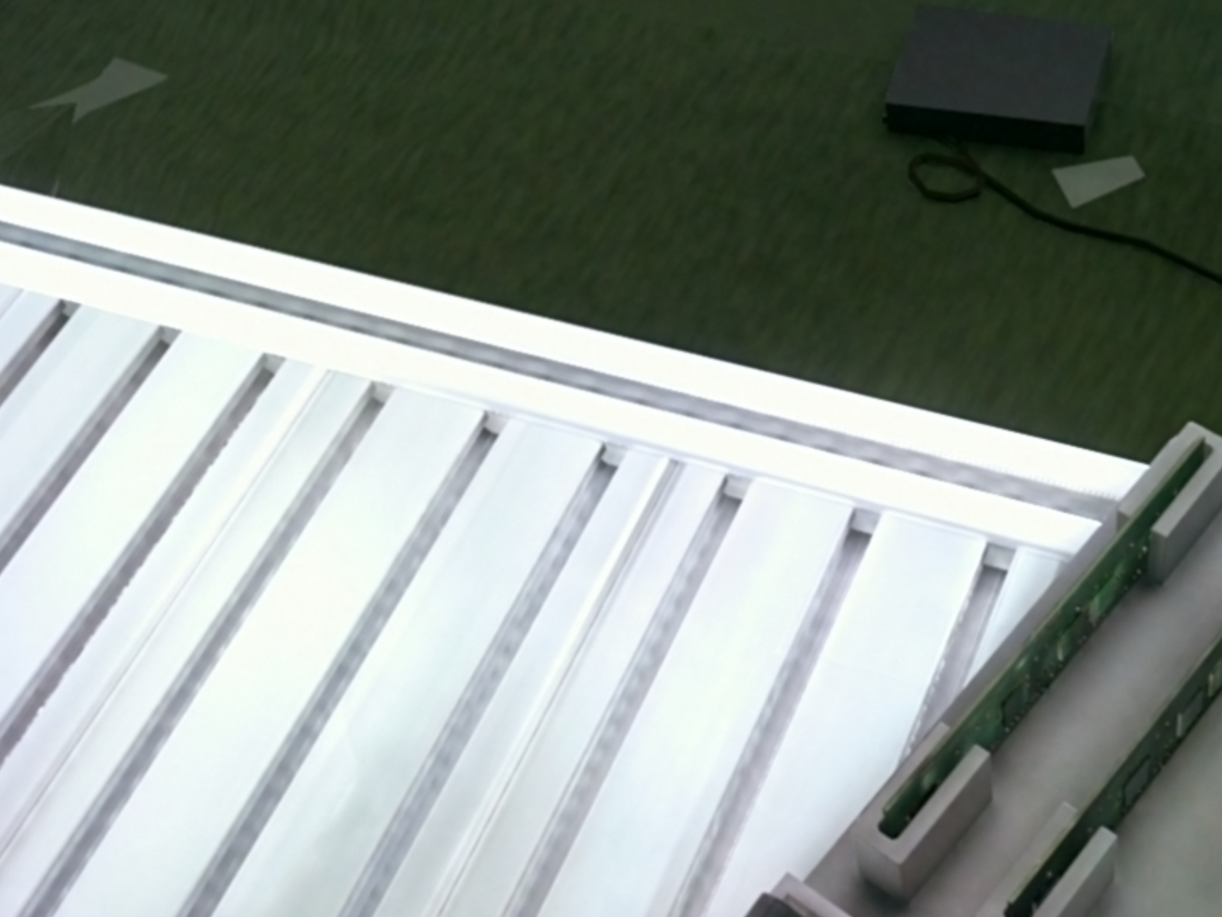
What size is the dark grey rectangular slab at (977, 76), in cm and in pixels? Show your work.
True size ≈ 20.9 cm
Opposite edges: (897, 66), (1101, 92)
Size in the image = √((1101 - 897)² + (92 - 66)²) = 206 px
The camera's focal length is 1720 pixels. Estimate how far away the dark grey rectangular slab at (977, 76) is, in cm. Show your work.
Depth = focal length × true size / size in the image = 1720 × 20.9 / 206 = 174.5 cm
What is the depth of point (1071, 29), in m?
1.760
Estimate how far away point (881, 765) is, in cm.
44.4
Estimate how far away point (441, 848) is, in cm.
44.2
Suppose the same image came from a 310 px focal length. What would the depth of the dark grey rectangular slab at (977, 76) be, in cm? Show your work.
Depth = focal length × true size / size in the image = 310 × 20.9 / 206 = 31.5 cm
